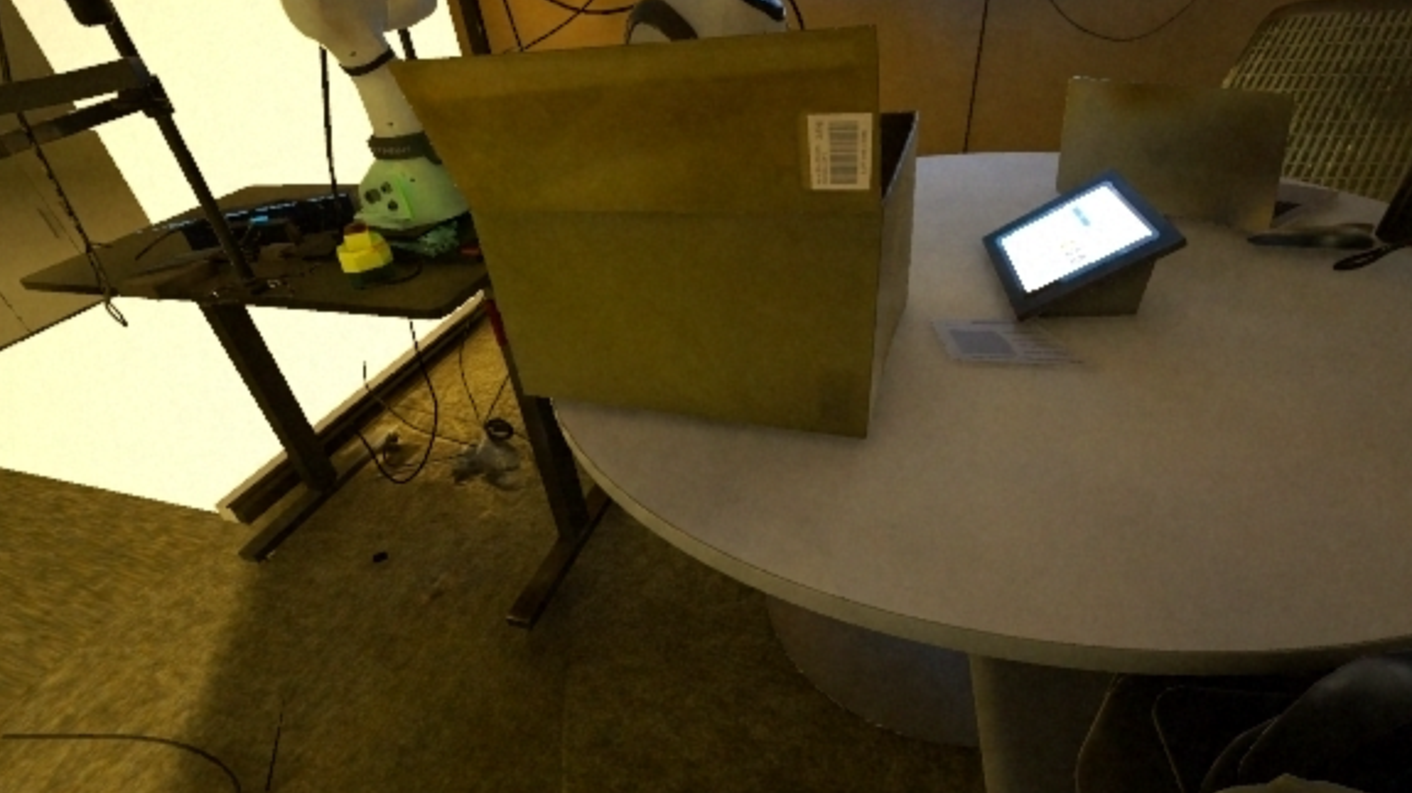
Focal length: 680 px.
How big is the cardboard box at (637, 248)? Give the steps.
True size ≈ 51.4 cm
Edge pixels: (485, 260), (913, 228)
Size in the image = sqrt((913 - 485)^2 + (260 - 228)^2) = 429 px
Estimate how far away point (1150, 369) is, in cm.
81.7
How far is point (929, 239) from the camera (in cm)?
119.9
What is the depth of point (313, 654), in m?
1.561
